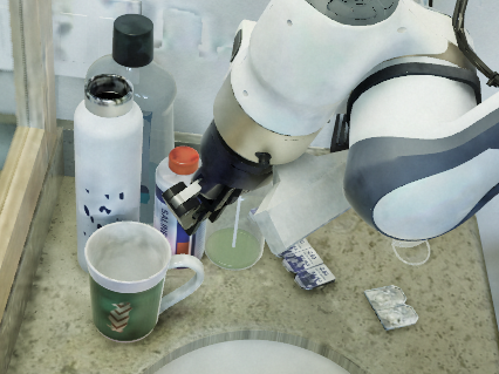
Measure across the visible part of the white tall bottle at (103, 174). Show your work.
Real size ≈ 7.0 cm
Opposite edges: (75, 174), (140, 174)
Size in the image = 140 - 75 = 65 px
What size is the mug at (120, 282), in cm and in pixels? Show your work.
Real size ≈ 11.5 cm
Opposite edges: (91, 311), (167, 239)
Size in the image = √((167 - 91)² + (311 - 239)²) = 105 px
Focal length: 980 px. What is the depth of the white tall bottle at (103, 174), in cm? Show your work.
Distance = focal length × real size / size in the image = 980 × 7.0 / 65 = 105.5 cm
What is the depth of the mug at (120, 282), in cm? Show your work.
Distance = focal length × real size / size in the image = 980 × 11.5 / 105 = 107.3 cm
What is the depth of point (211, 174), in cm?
83.8
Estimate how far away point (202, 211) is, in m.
0.912
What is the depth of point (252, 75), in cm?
73.6
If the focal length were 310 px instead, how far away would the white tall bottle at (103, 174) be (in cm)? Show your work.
Distance = focal length × real size / size in the image = 310 × 7.0 / 65 = 33.4 cm
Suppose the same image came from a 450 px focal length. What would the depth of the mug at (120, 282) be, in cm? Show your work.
Distance = focal length × real size / size in the image = 450 × 11.5 / 105 = 49.3 cm
